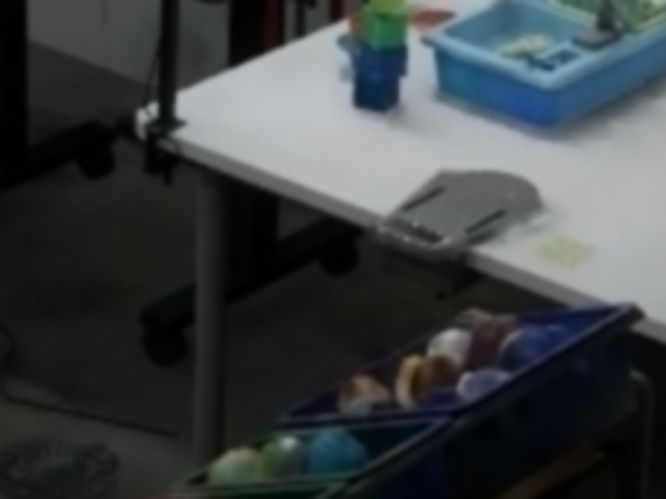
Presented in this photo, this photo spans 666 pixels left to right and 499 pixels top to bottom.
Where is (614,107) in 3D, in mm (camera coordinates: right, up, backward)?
(443, 224, -4876)

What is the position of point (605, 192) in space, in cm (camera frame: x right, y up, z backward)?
(40.4, 8.5, -459.6)

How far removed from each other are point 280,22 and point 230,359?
604 millimetres

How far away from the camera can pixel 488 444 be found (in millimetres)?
3575

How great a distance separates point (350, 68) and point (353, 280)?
0.846m

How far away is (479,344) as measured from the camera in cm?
380.7

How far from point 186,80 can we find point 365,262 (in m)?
0.815

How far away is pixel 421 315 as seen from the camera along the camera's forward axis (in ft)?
18.477

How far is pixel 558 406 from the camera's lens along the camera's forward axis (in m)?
3.671

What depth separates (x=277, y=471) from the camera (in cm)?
356.3

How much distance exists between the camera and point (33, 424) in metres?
5.243

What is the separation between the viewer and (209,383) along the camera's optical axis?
4.967m

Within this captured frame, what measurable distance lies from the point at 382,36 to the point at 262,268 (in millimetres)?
854

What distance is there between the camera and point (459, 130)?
477.7 centimetres

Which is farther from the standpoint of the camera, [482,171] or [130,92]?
[130,92]
